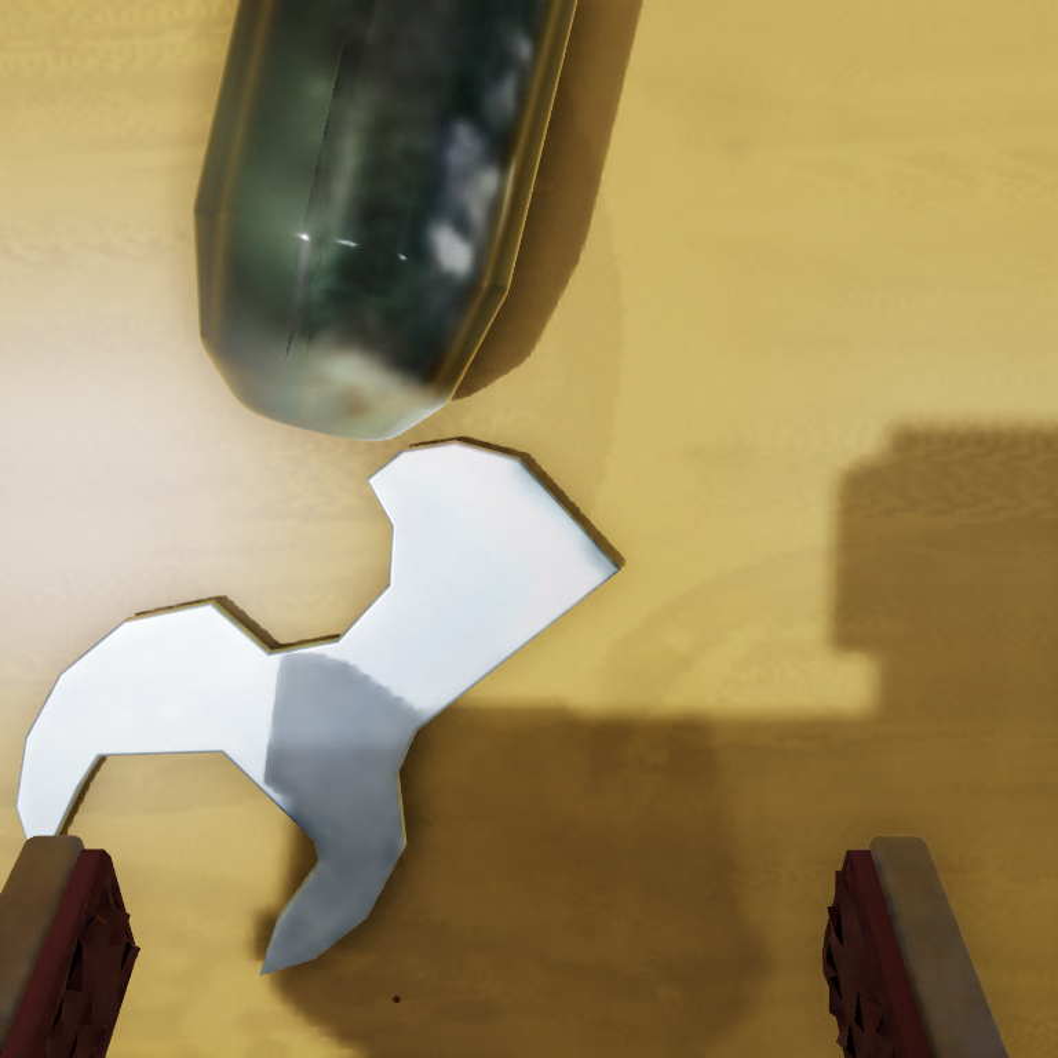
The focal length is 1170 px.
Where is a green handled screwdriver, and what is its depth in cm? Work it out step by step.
Location: (431, 153)
Opposite edges: (201, 164), (522, 232)
Apparent size = √((522 − 201)² + (232 − 164)²) = 328 px
True size ≈ 3.2 cm
Distance from the camera = focal length × true size ÷ apparent size = 1170 × 3.2 ÷ 328 = 11.4 cm
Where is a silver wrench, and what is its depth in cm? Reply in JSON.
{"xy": [190, 683], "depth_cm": 14.8}
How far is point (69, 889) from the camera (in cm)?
10.6
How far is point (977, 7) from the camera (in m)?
0.134
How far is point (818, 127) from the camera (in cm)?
13.7
